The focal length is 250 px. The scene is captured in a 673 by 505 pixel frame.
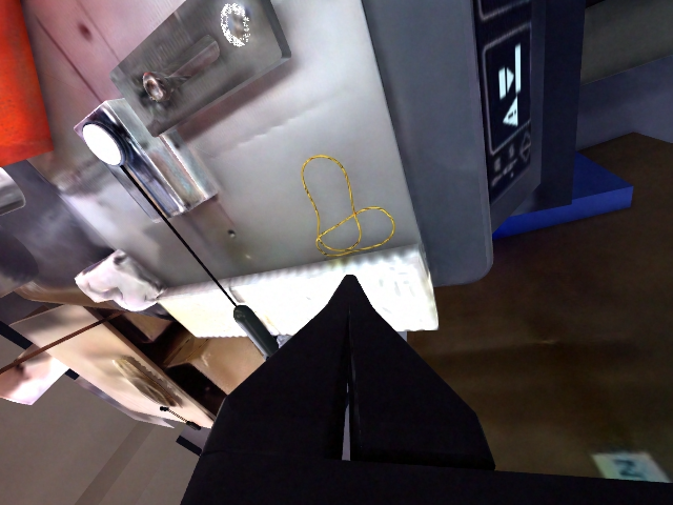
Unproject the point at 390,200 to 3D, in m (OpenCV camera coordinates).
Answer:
(0.035, -0.034, 0.164)

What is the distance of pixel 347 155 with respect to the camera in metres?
0.154

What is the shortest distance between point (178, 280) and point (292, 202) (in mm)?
193

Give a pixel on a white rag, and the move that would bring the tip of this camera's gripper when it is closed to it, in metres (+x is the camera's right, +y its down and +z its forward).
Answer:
[128,282], offset (-0.232, 0.018, 0.158)

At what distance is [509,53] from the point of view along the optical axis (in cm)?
13.6

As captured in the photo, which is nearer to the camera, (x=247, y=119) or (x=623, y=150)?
(x=247, y=119)

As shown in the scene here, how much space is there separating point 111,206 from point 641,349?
0.620m

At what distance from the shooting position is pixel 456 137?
0.136 metres

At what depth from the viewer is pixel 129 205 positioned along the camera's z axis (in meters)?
0.233

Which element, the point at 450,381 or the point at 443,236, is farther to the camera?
the point at 450,381

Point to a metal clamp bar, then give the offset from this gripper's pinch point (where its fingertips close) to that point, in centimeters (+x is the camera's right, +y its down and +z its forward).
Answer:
(264, 39), offset (-3.7, -10.7, -0.7)

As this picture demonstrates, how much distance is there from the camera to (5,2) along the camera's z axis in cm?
14.4

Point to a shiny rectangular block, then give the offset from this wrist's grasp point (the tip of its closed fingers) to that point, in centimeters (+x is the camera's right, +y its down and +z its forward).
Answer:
[166, 183], offset (-11.9, -6.1, 5.2)

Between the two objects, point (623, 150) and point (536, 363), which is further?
point (623, 150)

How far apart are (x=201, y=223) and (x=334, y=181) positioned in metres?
0.133

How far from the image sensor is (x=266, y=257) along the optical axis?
0.743 ft

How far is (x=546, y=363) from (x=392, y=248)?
13.32 inches

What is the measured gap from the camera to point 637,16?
1.484ft

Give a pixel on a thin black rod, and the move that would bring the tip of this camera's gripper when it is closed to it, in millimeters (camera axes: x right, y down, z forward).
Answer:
(244, 317), offset (-92, 45, 118)

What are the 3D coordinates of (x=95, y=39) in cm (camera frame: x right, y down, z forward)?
(-14.5, -12.8, 15.1)

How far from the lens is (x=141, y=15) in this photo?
5.41 inches
